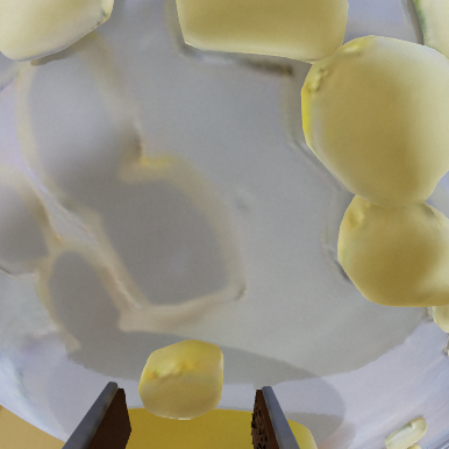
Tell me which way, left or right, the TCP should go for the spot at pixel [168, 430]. Left.
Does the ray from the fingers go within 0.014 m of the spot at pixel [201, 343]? No.
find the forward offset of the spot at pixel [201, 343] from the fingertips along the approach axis Approx. 7 mm.
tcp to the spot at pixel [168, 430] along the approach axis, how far Approx. 16 mm.
